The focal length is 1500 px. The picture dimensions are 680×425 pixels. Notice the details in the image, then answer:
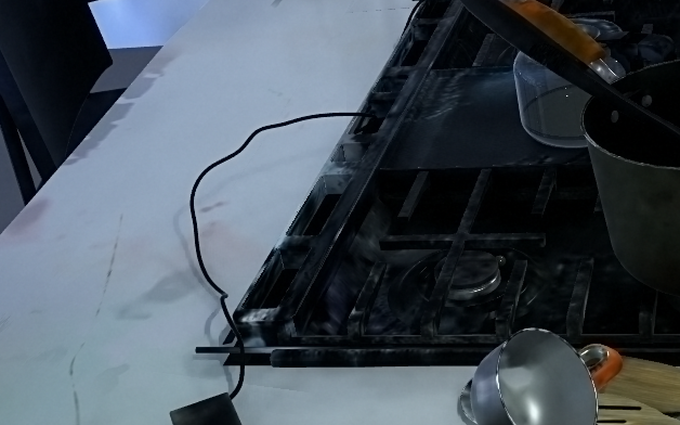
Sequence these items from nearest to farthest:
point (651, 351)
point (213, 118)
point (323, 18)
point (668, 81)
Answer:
point (651, 351)
point (668, 81)
point (213, 118)
point (323, 18)

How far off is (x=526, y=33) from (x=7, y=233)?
0.63 m

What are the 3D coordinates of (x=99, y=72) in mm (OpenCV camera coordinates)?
(-396, -231, 2475)

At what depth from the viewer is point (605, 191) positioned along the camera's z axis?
1.16 m

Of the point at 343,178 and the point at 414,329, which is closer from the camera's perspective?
the point at 414,329

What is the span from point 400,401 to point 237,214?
1.273 ft

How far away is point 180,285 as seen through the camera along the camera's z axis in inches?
55.22

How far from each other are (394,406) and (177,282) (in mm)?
317

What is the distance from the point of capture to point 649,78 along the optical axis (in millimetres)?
1236

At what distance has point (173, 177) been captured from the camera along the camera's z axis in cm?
160.7

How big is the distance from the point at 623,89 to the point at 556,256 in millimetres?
193

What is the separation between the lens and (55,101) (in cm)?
226.6

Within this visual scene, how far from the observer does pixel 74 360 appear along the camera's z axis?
1.33 metres

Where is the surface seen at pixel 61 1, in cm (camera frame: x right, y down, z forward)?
(-44.5, -33.6, 240.1)

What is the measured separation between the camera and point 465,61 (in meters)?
1.73

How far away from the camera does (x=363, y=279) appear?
136.4 centimetres

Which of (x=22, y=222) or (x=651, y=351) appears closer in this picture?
(x=651, y=351)
